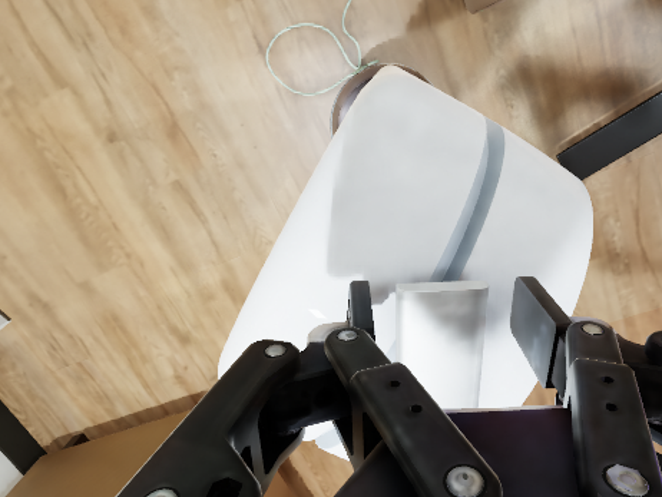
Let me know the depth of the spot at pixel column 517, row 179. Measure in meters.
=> 0.203 m or so.
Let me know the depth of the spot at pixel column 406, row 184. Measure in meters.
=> 0.188 m or so.
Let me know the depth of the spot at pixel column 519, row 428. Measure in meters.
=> 0.090 m or so.
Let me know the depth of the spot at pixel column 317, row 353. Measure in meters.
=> 0.127 m or so.
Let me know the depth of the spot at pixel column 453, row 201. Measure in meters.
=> 0.189 m or so.
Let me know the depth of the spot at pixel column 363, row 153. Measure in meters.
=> 0.190 m or so.
